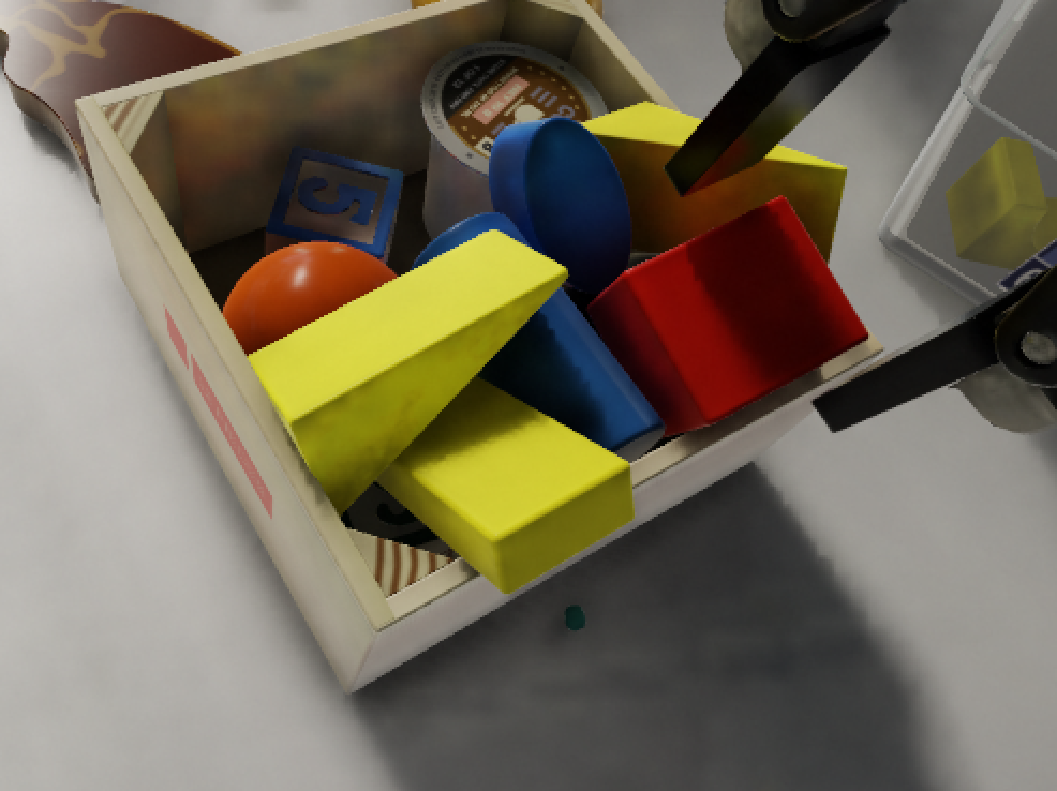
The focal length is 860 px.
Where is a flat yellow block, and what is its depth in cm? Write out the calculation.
Position in the image: (524, 470)
Endpoints: (456, 552), (568, 427)
Apparent size = √((568 − 456)² + (552 − 427)²) = 168 px
Physical size ≈ 3.1 cm
Distance from the camera = focal length × physical size ÷ apparent size = 860 × 3.1 ÷ 168 = 15.9 cm
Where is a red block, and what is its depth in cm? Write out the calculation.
Position in the image: (781, 305)
Endpoints: (684, 243), (767, 394)
Apparent size = √((767 − 684)² + (394 − 243)²) = 172 px
Physical size ≈ 3.3 cm
Distance from the camera = focal length × physical size ÷ apparent size = 860 × 3.3 ÷ 172 = 16.5 cm
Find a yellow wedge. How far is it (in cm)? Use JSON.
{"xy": [369, 380], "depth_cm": 15.2}
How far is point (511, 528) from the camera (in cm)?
13.8
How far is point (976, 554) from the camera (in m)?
0.245
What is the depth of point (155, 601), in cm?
20.3
